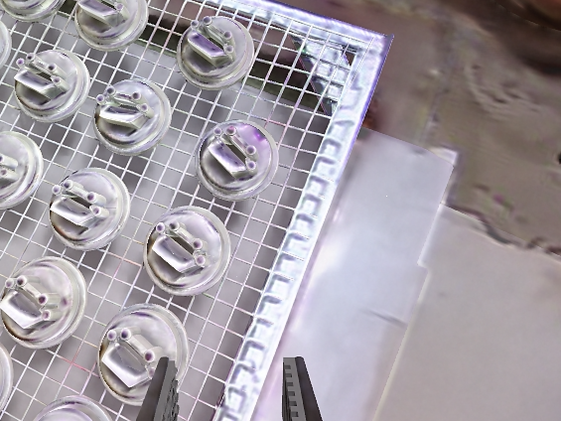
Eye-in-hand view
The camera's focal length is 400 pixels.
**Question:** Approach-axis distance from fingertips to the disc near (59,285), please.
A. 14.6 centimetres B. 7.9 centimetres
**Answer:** A.

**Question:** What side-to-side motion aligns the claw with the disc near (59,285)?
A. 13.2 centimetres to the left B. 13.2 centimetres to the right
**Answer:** A.

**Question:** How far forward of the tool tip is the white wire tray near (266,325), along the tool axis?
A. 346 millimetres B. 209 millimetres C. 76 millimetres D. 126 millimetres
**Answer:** D.

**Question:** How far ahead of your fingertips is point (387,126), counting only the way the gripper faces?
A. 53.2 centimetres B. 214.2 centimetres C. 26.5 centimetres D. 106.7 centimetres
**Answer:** C.

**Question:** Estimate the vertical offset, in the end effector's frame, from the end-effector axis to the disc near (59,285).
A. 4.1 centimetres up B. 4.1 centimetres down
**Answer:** B.

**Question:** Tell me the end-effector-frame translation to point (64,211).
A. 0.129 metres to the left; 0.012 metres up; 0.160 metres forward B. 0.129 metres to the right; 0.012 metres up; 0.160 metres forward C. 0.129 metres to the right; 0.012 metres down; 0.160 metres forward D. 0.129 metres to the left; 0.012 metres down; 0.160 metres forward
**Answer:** A.

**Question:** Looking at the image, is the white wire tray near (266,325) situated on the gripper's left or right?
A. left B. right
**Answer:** B.

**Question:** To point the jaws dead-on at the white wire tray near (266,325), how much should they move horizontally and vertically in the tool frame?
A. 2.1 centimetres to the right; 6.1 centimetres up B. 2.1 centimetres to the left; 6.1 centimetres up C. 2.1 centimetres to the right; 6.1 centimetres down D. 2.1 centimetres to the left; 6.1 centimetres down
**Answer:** C.

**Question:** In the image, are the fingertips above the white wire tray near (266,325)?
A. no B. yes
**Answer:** A.

